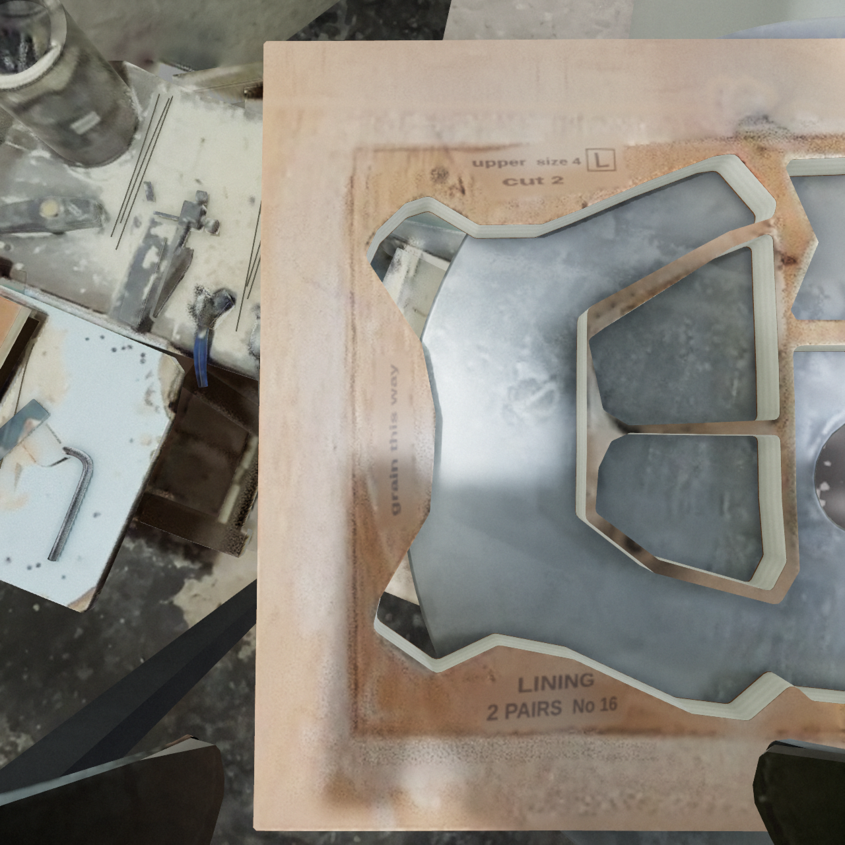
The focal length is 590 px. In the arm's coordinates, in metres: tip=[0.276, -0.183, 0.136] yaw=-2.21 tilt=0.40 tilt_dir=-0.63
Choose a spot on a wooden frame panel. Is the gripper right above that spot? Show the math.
Wooden frame panel: pixel (372, 707)
Where the gripper would land: (452, 581)
Offset right in the picture: about -0.027 m
Offset up in the picture: about -0.036 m
Picture right, in the arm's axes = (cos(yaw), sin(yaw)) = (cos(-2.21), sin(-2.21)) = (-0.597, -0.803)
Picture up, in the arm's axes = (-sin(yaw), cos(yaw)) = (0.803, -0.597)
Move = offset right * picture right + offset up * picture up = -0.027 * (-0.597, -0.803) + (-0.036) * (0.803, -0.597) = (-0.013, 0.043) m
New position = tip + move = (0.276, -0.183) + (-0.013, 0.043) = (0.263, -0.140) m
Length of the move = sqrt((-0.013)^2 + 0.043^2) = 0.045 m
Lined up (within 0.02 m)? 0.045 >= 0.02, so no
